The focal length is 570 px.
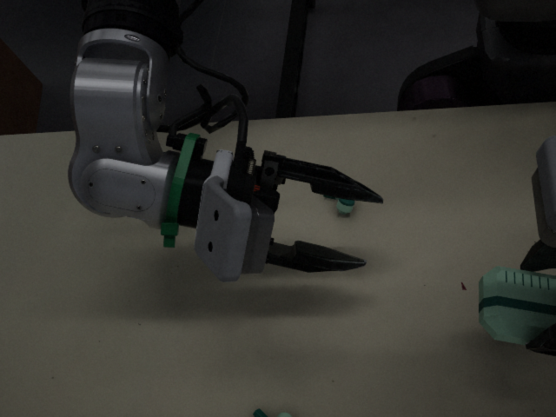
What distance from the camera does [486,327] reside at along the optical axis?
1.118 feet

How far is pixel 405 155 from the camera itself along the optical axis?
50.3 cm

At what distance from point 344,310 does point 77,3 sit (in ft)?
6.071

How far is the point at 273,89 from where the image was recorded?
5.165ft

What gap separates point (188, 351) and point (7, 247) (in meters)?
0.230

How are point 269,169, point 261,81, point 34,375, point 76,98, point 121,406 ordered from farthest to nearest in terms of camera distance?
point 261,81
point 34,375
point 121,406
point 269,169
point 76,98

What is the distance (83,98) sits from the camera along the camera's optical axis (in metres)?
0.352

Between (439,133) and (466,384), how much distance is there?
0.217 metres

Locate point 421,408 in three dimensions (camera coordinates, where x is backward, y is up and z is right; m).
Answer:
(-0.406, -0.143, 0.103)

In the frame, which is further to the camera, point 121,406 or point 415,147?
point 415,147

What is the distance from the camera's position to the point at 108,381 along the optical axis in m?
0.471

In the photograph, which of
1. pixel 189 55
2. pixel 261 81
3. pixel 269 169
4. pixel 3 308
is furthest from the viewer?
pixel 189 55

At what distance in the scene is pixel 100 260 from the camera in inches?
20.79

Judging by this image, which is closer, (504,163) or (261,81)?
(504,163)

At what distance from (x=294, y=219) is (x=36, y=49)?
1.705 m

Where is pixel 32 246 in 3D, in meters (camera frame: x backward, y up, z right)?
(-0.554, -0.037, -0.240)

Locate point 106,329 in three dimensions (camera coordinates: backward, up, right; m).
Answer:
(-0.494, -0.105, -0.149)

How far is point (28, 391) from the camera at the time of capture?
1.589ft

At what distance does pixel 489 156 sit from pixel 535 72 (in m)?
0.152

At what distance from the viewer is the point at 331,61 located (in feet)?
5.159

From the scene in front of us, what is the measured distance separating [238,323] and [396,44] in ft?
4.123

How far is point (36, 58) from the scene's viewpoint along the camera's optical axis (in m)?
1.872

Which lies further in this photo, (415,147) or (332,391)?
(415,147)
